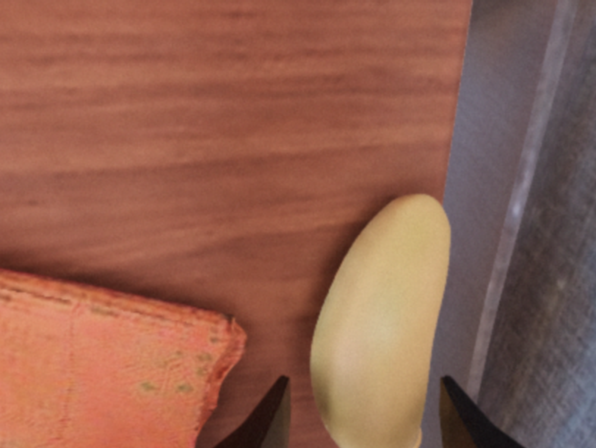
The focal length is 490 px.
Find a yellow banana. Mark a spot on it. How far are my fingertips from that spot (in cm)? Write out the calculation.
Where the fingertips would meet: at (365, 395), depth ≈ 13.9 cm
Yellow banana: at (378, 362), depth ≈ 12.0 cm
Forward = object depth − fingertip depth = 12.0 − 13.9 = -1.9 cm
Right of the fingertips ≈ 0.3 cm
Down from the fingertips ≈ -1.3 cm
Straight-line distance = √(forward² + right² + down²) = √((-1.9)² + 0.3² + (-1.3)²) = 2.3 cm
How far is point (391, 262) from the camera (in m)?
0.11
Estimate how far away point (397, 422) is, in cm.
12.8
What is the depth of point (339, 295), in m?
0.12
